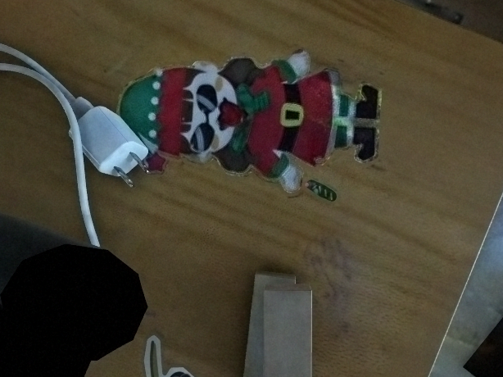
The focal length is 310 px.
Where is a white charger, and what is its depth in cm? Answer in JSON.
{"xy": [110, 151], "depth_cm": 17.0}
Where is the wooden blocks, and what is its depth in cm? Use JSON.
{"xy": [286, 330], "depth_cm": 15.4}
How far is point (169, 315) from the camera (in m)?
0.198
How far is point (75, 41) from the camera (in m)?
0.200
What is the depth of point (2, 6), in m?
0.200
